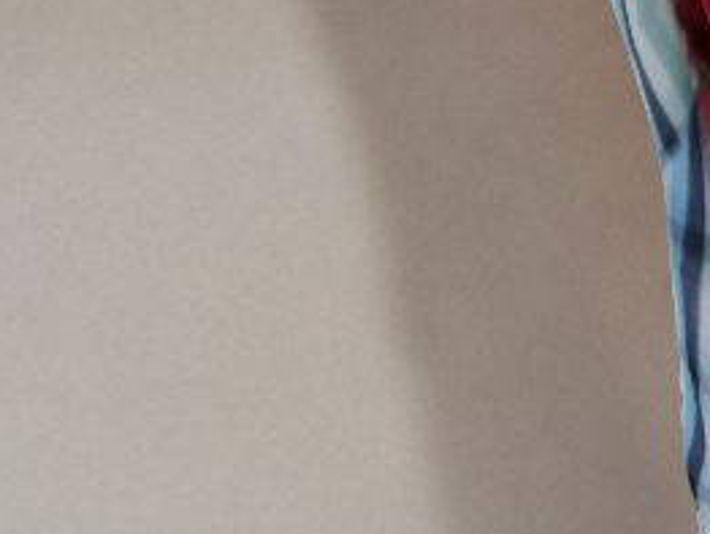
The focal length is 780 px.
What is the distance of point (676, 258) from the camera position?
0.25m

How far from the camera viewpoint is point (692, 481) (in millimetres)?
278

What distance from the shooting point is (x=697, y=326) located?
0.25 metres

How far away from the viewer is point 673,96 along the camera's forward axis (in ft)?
0.78

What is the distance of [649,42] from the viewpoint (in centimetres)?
24.0

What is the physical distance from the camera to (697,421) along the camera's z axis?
0.27m
